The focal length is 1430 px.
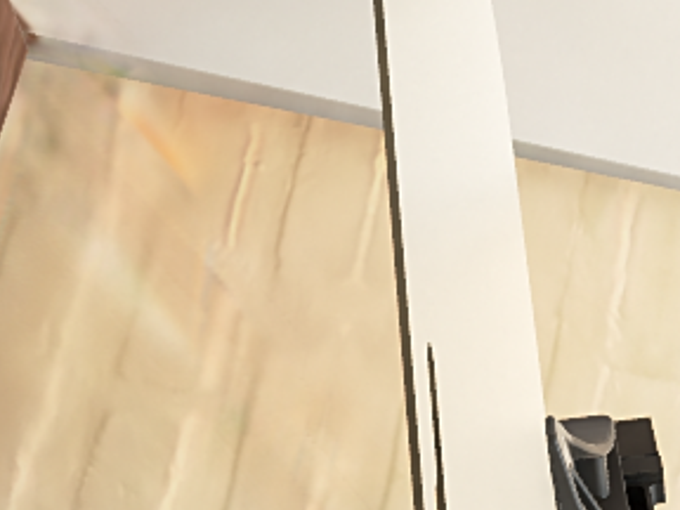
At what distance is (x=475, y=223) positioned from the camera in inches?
7.95

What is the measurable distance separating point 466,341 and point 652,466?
37.9 centimetres

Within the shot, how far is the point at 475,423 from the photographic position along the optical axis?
0.563ft

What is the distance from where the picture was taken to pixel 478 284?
195mm

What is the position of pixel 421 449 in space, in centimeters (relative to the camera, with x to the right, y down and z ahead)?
(0.7, 1.7, 12.5)

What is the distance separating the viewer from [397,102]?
0.132m

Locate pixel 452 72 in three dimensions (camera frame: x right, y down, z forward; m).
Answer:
(0.015, -0.024, 0.190)

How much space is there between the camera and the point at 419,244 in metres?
0.137

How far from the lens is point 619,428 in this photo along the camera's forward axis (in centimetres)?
58.7

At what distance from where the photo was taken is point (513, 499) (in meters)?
0.218

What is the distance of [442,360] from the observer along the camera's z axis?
14.6cm

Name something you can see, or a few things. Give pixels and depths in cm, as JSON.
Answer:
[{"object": "flat white panel", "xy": [456, 381], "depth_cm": 15.6}]

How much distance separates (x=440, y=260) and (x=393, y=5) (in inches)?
1.16
